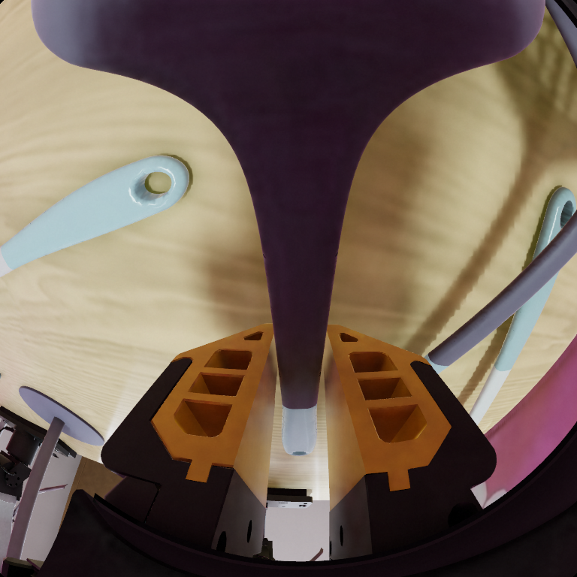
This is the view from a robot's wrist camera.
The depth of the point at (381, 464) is 0.037 m.
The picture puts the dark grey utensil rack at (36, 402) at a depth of 0.242 m.
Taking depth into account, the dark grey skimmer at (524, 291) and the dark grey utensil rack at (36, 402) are 0.478 m apart.
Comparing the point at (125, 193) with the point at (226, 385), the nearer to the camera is the point at (226, 385).
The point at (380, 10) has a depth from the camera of 0.017 m.
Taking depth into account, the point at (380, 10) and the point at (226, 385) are 0.076 m apart.
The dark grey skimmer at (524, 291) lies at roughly 0.077 m from the camera.
